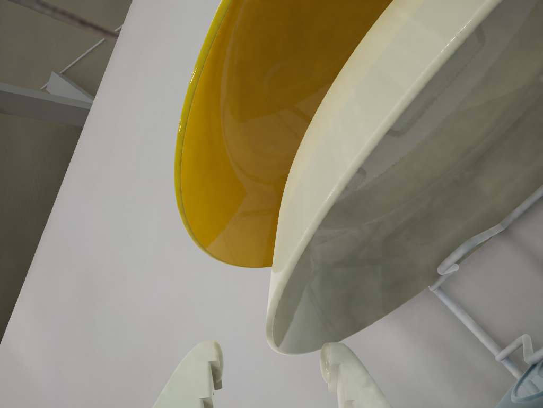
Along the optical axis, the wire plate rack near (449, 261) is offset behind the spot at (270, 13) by 0.029 metres.
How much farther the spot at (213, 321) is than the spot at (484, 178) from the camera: 0.131 metres.
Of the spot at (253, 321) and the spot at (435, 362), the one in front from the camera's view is the spot at (435, 362).
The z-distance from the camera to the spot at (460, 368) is 0.265 metres.
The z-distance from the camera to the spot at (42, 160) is 1.696 metres.
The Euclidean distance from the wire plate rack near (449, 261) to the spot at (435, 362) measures 0.127 metres.
